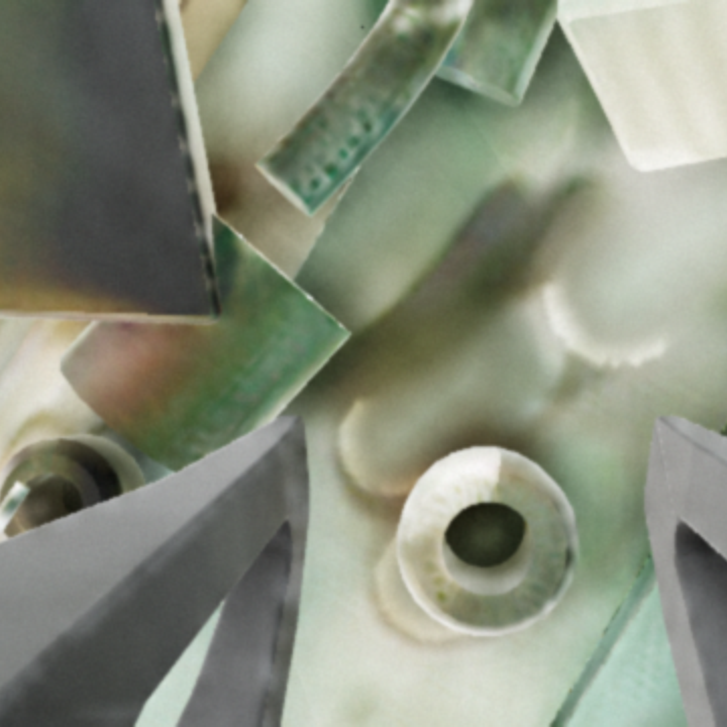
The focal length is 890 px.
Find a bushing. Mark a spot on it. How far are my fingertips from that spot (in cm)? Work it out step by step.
Where the fingertips would meet: at (478, 458), depth ~ 11.7 cm
Bushing: at (471, 612), depth ~ 11.3 cm
Ahead = object depth - fingertip depth = 11.3 - 11.7 = -0.4 cm
Right of the fingertips ~ -0.1 cm
Down from the fingertips ~ 1.9 cm
Total distance = sqrt(ahead**2 + right**2 + down**2) = sqrt((-0.4)**2 + (-0.1)**2 + 1.9**2) = 1.9 cm
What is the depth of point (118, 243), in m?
0.103
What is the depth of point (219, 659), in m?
0.096
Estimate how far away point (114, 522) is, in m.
0.067
